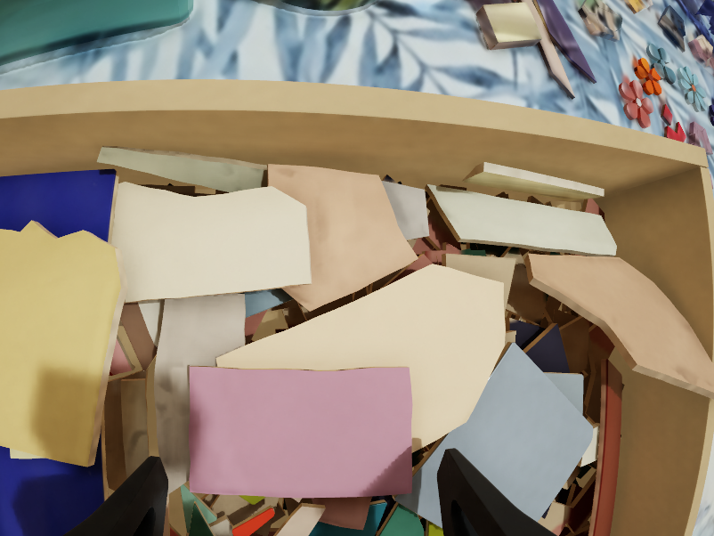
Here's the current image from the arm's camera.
Which is closer to the manipulator's fingertips, the pink tile at (x=342, y=447) or the yellow tile at (x=28, y=291)? The pink tile.
Relative to the TCP, is the cream tile at (x=458, y=320) off to the right? (Y/N) Y.
Report the distance the cream tile at (x=458, y=320) lies ahead of the fingertips along the gripper's heading. Answer in inches. Approximately 1.4 in.
Gripper-to-surface at (x=530, y=215) alignment offset, please. Answer in inches. Right by 3.8 in, then up by 1.8 in.
What is the current distance between the fingertips and the surface at (x=621, y=264) in inches? Approximately 6.2 in.
In the wrist camera image, what side-to-side and up-down translation aligns the tool tip with the surface at (x=203, y=423) in inches? Left by 1.2 in, then up by 0.1 in.
If the gripper moves 1 in in the direction it points, is it still short of the surface at (x=530, y=215), or not? (Y/N) Y.
